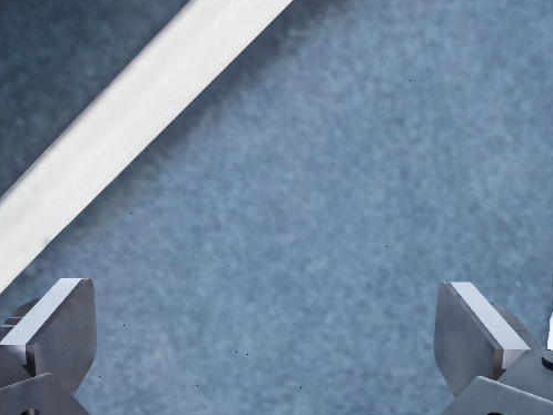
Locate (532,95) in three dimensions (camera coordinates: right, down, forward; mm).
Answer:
(145, -64, 332)

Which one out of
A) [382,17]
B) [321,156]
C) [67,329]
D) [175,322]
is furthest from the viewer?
[175,322]

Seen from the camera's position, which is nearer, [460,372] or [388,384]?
[460,372]

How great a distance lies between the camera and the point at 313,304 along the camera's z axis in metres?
0.367

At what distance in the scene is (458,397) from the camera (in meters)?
0.083

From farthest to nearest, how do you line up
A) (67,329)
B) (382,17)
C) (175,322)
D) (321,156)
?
(175,322), (321,156), (382,17), (67,329)

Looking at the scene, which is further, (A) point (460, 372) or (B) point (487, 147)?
(B) point (487, 147)

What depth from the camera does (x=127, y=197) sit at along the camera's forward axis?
349 millimetres

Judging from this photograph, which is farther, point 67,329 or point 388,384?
point 388,384

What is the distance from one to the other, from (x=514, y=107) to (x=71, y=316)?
0.284m

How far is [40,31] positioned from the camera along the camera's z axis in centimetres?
32.3

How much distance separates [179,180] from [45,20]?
0.115 m

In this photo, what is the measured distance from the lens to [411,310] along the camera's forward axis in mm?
368

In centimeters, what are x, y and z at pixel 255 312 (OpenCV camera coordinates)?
(-1.3, 6.5, 36.9)

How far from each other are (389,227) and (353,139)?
0.191ft

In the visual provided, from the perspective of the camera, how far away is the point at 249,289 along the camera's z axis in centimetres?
36.5

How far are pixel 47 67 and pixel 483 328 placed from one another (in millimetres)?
289

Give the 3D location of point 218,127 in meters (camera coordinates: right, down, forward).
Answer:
(-0.033, -0.046, 0.337)

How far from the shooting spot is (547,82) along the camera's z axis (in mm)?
330

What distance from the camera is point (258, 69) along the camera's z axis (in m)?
0.328

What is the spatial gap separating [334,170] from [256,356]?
5.10 inches

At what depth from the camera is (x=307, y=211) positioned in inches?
13.82
